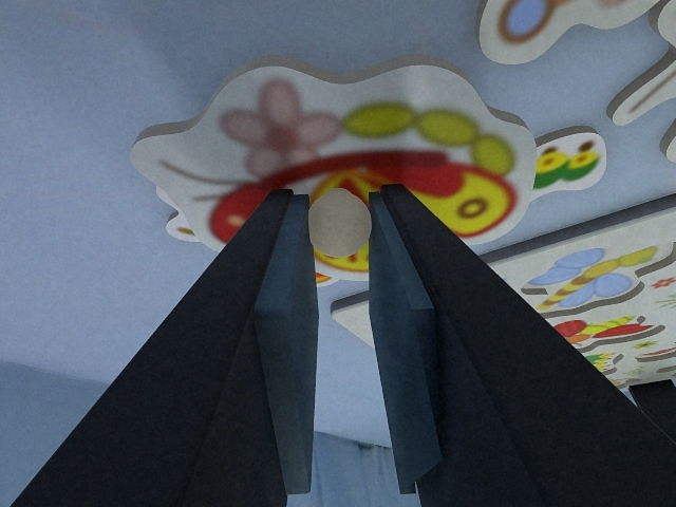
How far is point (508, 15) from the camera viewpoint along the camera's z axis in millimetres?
69

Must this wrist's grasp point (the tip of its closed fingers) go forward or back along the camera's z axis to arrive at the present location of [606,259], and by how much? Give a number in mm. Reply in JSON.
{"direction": "forward", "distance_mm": 72}

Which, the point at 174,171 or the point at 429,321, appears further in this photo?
the point at 174,171

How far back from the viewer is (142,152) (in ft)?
0.186

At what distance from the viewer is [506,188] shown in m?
0.066

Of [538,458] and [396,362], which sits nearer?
[538,458]

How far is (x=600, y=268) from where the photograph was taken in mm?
149

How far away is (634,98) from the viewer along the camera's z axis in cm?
8.5

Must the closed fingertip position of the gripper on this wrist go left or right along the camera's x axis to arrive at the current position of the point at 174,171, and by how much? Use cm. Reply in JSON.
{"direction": "left", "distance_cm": 2.9}

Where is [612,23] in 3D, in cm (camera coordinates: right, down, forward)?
(5.7, -4.8, 7.1)

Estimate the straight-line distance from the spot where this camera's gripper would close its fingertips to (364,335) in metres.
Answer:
0.123

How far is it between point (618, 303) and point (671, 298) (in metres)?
0.025

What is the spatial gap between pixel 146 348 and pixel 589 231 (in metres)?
0.145

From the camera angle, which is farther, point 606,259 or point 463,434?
point 606,259

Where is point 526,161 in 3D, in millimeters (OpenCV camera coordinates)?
(34, -17, 61)

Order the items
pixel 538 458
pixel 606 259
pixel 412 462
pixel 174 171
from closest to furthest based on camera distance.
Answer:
pixel 538 458 < pixel 412 462 < pixel 174 171 < pixel 606 259

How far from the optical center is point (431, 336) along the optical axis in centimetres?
3.0

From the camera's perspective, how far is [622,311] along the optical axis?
0.177 meters

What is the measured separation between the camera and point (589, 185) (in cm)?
10.8

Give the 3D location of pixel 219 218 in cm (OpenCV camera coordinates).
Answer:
(-2.4, -0.7, 7.0)

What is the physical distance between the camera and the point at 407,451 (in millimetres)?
38

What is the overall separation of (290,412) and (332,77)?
0.146 ft

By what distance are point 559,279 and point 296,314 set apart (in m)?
0.157

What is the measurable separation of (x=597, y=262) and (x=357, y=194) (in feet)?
0.434

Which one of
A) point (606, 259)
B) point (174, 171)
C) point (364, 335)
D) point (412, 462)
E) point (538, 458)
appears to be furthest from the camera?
point (364, 335)

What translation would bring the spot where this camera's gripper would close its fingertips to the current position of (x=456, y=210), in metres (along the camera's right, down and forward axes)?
(0.024, -0.010, 0.000)
